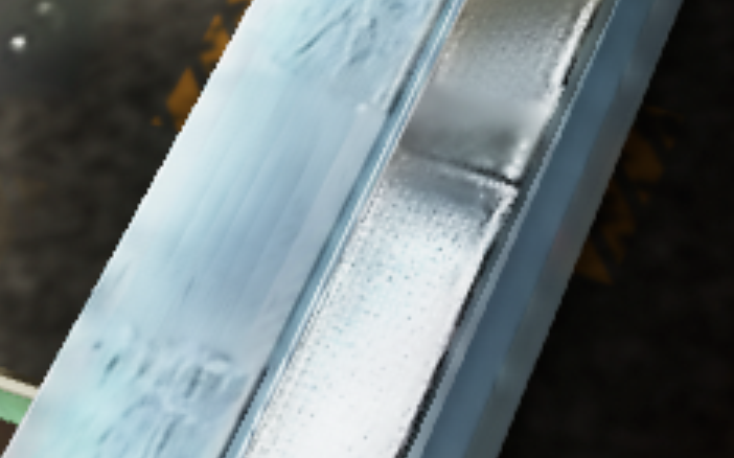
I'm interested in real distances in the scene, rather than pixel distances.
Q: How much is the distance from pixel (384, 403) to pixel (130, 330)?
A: 4.3in
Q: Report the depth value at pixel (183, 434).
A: 26.7in
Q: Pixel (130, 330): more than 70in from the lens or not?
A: no
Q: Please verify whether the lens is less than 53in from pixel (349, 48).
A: yes
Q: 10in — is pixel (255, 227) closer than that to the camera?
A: no
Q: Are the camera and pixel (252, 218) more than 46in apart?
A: no
